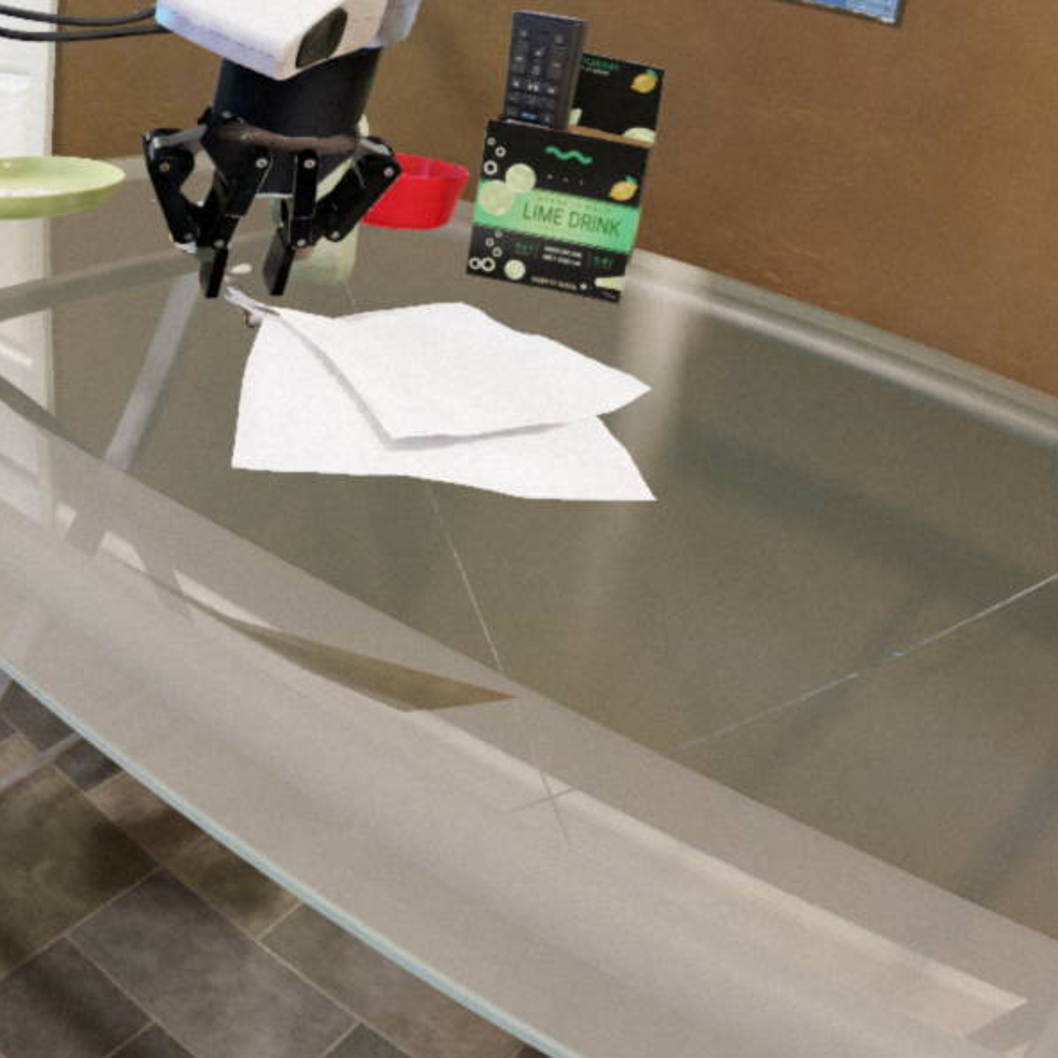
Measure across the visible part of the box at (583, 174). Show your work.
True size ≈ 11.2 cm
Edge pixels: (483, 154), (646, 187)
Size in the image = √((646 - 483)² + (187 - 154)²) = 166 px
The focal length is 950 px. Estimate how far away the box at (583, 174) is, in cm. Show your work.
Distance from the camera = focal length · true size / size in the image = 950 · 11.2 / 166 = 64.1 cm
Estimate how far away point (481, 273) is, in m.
0.648
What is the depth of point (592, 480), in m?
0.383
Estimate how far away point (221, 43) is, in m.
0.332
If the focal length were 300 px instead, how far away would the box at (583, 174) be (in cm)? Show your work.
Distance from the camera = focal length · true size / size in the image = 300 · 11.2 / 166 = 20.2 cm
